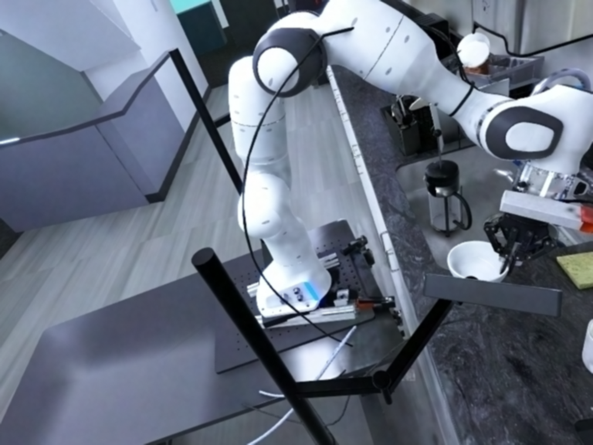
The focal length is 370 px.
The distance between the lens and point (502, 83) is 114.9 centimetres.
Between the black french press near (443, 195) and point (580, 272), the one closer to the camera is point (580, 272).
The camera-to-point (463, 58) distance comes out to 134.4 centimetres.
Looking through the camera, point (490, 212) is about 122.1 centimetres away.
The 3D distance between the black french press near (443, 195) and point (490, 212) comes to 23.6 centimetres.
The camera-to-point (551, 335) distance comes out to 72.5 centimetres.
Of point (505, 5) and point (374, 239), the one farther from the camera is point (374, 239).
